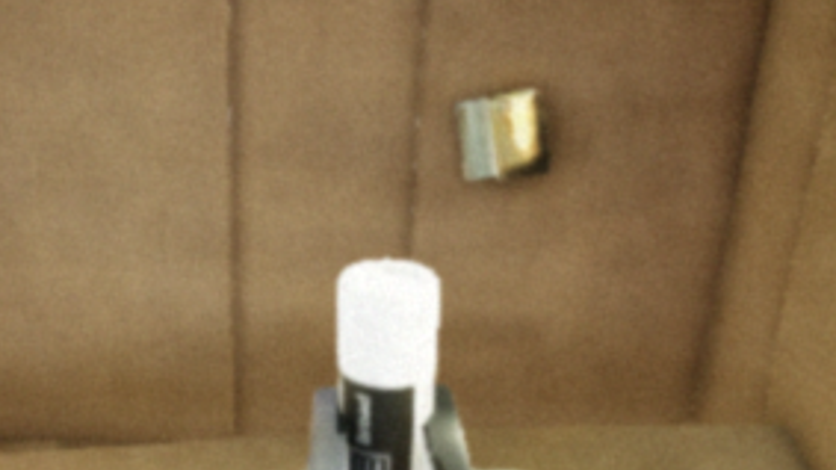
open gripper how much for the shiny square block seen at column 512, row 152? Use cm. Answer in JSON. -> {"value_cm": 4.4}
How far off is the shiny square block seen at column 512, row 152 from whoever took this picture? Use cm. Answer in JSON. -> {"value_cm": 41.0}
